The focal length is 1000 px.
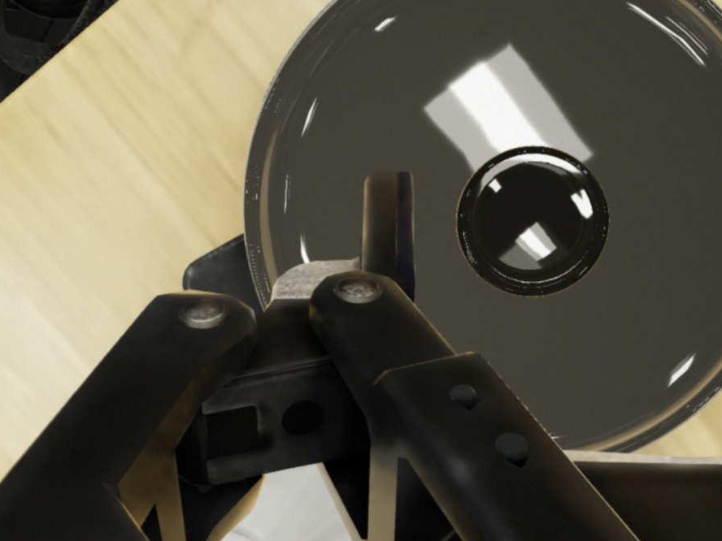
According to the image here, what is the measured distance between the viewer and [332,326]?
4.57 inches

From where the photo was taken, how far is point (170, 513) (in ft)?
0.34

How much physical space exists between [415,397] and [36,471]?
0.118 ft

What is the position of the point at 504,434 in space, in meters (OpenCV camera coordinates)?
(0.013, 0.015, 0.090)

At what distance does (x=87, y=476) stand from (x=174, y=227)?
0.661 ft

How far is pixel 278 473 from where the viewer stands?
29.3 cm

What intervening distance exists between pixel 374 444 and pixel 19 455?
0.733 feet

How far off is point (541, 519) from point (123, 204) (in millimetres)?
227

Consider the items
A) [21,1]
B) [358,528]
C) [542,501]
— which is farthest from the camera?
[21,1]

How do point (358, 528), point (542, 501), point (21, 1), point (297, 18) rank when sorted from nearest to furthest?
point (542, 501)
point (358, 528)
point (297, 18)
point (21, 1)

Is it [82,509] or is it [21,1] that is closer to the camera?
[82,509]

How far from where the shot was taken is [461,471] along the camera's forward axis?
0.287ft

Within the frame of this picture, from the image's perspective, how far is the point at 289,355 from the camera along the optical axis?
0.12 m

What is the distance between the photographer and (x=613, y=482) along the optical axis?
0.318 ft

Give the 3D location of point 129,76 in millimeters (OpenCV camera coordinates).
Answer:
(-66, -55, 284)

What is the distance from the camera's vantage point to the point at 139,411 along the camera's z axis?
0.10 m

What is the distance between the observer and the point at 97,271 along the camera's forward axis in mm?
292

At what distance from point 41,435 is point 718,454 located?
240mm

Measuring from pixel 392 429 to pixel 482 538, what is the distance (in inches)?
0.77

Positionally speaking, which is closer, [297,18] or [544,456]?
[544,456]

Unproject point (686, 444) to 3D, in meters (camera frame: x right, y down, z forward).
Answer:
(0.095, 0.051, 0.293)

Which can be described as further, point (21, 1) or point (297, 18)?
point (21, 1)

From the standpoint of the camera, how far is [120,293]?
29.3 centimetres
